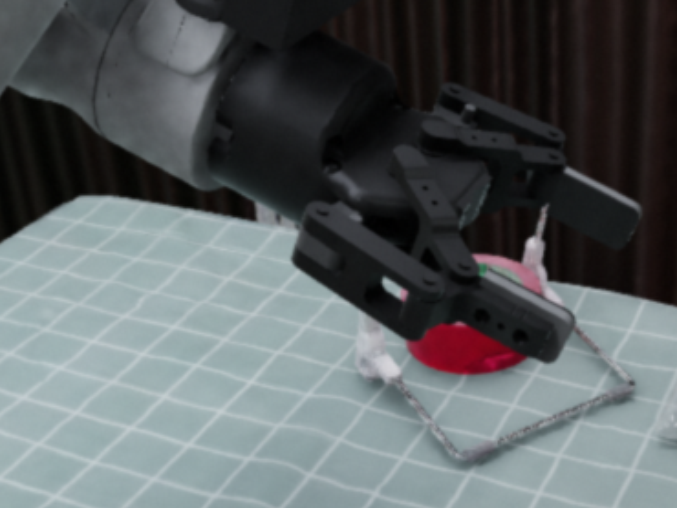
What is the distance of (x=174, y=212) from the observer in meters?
1.128

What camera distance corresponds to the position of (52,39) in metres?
0.492

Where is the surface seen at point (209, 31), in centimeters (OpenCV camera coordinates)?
(-4.8, -8.3, 46.1)

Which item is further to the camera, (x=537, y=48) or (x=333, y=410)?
(x=537, y=48)

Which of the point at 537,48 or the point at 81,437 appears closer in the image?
the point at 81,437

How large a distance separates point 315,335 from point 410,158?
1.576ft

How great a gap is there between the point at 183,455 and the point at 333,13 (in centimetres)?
43.4

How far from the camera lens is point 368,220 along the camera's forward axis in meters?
0.466

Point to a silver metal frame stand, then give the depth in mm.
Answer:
(374,357), 850 mm

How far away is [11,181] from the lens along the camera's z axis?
51.85 inches

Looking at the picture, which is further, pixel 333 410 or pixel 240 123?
pixel 333 410

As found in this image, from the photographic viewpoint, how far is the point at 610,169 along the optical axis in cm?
108.4

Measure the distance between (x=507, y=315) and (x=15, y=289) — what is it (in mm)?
693

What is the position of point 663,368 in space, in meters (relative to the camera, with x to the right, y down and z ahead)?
(0.234, 0.082, 0.852)

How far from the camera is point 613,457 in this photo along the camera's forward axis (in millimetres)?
773

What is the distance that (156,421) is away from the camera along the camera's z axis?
0.860m

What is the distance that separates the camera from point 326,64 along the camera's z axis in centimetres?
47.3

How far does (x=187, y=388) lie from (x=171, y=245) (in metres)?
0.221
